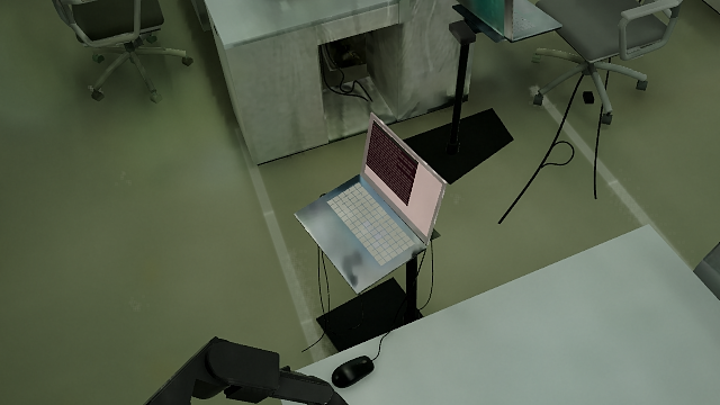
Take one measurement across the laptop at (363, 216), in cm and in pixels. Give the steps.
True span: about 37.5 cm
Endpoints: (327, 256), (420, 157)
Span in pixels = sqrt((420 - 327)^2 + (256 - 157)^2) = 136 px
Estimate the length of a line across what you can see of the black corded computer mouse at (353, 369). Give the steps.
True span: about 11.8 cm
Endpoints: (333, 384), (370, 358)
Span in pixels = sqrt((370 - 333)^2 + (384 - 358)^2) = 45 px
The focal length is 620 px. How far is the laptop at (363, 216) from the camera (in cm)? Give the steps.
Distance from the camera = focal length * true span / span in pixels = 620 * 37.5 / 136 = 171.0 cm
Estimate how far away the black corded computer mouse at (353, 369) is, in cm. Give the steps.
Distance from the camera = focal length * true span / span in pixels = 620 * 11.8 / 45 = 162.6 cm
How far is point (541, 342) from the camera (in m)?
1.682
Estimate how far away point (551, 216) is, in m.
2.880
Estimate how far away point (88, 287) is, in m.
2.742
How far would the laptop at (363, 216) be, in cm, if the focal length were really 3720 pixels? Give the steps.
Distance from the camera = focal length * true span / span in pixels = 3720 * 37.5 / 136 = 1025.7 cm
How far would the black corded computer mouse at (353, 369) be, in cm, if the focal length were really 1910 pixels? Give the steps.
Distance from the camera = focal length * true span / span in pixels = 1910 * 11.8 / 45 = 500.8 cm
